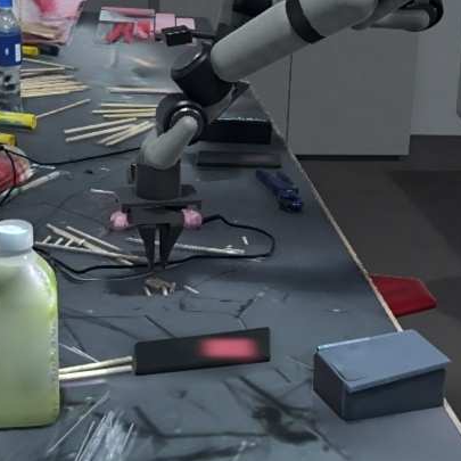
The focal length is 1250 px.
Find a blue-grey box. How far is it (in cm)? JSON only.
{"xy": [351, 371], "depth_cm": 134.1}
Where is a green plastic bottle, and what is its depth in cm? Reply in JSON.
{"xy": [1, 373], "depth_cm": 124.1}
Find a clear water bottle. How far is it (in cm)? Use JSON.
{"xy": [0, 49], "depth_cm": 228.8}
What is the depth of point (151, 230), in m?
1.564
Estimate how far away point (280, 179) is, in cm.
212.2
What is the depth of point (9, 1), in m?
2.280
